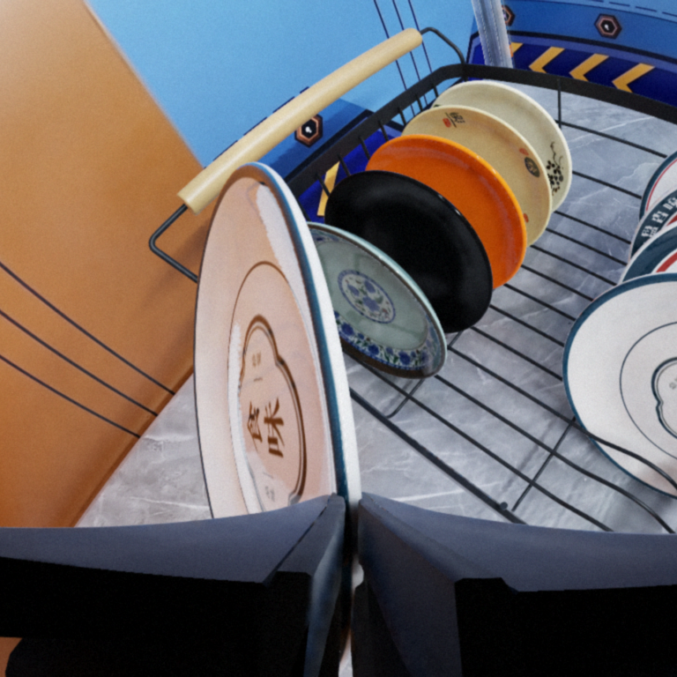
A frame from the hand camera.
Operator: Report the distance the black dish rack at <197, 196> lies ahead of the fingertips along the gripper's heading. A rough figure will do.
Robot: 0.17 metres.
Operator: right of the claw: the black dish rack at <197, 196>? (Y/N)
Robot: N.
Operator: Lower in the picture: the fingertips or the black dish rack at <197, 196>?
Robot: The fingertips.
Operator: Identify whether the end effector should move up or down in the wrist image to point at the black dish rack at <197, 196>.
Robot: Up.
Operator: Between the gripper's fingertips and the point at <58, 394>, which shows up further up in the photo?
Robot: The point at <58, 394>.
